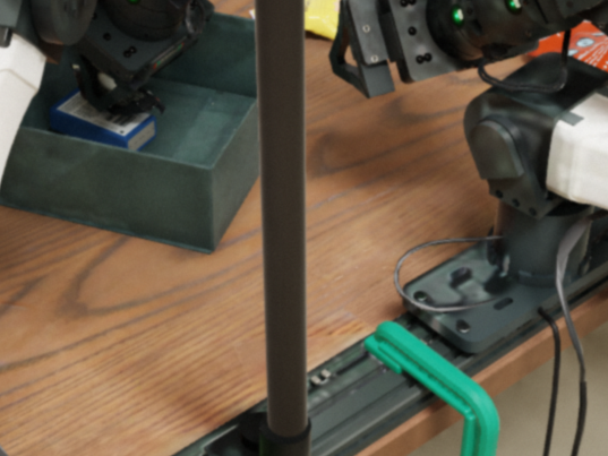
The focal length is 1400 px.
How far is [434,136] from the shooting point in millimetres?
1127

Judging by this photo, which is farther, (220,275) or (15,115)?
(220,275)

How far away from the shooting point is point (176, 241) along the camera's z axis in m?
1.016

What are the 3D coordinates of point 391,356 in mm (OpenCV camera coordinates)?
(55, 82, 891)

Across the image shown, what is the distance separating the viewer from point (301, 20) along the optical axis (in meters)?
0.635

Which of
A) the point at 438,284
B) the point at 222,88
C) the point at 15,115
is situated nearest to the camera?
the point at 15,115

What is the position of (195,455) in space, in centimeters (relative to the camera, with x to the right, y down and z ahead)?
(-6.6, 13.7, 84.5)

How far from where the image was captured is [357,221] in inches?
41.05

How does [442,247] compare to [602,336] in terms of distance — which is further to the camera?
[602,336]

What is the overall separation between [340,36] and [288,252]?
11.18 inches

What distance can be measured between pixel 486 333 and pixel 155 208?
0.850 ft

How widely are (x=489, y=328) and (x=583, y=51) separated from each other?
37.0cm

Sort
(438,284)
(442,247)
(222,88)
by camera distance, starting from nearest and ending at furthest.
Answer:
(438,284) < (442,247) < (222,88)

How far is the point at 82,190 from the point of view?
101.5 cm

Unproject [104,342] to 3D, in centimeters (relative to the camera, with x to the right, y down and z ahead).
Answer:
(-13.4, 7.7, 93.9)

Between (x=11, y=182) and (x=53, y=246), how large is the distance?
0.200ft

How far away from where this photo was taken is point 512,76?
89.0 centimetres

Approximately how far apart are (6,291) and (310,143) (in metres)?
0.279

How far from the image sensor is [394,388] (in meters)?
0.884

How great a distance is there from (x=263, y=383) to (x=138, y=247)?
16.4cm

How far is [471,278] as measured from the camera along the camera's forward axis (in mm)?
939

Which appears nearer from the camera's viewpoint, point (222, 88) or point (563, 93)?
point (563, 93)

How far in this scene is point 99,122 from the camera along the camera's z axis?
1.089m
